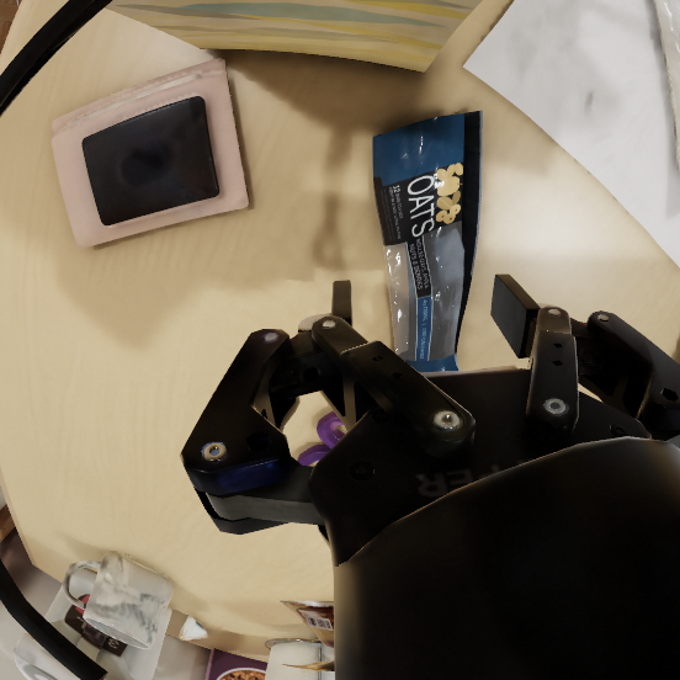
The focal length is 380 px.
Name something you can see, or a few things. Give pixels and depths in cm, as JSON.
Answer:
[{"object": "flat pink rectangle", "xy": [192, 148], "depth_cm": 15.5}, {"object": "marble mug", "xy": [126, 580], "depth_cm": 36.0}, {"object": "white sheet", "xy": [590, 41], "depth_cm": 12.0}, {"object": "snack wrapper", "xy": [416, 171], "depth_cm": 15.1}]

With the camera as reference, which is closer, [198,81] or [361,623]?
[361,623]

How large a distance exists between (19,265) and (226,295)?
170 mm

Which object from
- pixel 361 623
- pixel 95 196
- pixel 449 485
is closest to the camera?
pixel 361 623

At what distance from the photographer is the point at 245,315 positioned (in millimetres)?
211

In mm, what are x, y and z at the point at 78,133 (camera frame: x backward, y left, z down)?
(-150, 143, -104)

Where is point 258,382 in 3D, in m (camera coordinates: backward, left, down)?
(-0.099, 0.021, 0.011)

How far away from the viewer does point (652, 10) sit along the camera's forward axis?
0.328 feet

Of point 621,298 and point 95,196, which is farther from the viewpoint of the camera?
point 621,298

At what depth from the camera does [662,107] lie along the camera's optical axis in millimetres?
129

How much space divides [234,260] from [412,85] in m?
0.126

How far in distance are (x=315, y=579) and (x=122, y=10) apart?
46.7 cm

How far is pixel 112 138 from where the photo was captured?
5.90 inches

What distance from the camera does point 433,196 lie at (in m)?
0.156

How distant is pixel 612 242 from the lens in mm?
174

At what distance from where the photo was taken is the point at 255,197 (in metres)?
0.178

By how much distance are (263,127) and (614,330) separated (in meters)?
0.173

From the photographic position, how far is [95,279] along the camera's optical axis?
0.675 feet
